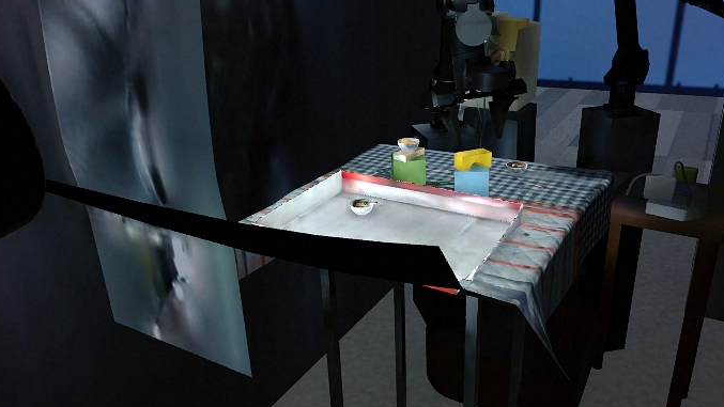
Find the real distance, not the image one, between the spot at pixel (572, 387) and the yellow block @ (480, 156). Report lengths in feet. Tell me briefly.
Roughly 2.6 feet in a straight line.

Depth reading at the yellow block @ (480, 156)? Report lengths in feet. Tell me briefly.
It's about 3.4 feet away.

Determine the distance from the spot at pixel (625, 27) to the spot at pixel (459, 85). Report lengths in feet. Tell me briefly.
The distance is about 2.5 feet.

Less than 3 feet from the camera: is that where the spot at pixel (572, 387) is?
no

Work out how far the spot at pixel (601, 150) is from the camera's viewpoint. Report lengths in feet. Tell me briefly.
Roughly 5.2 feet from the viewpoint.

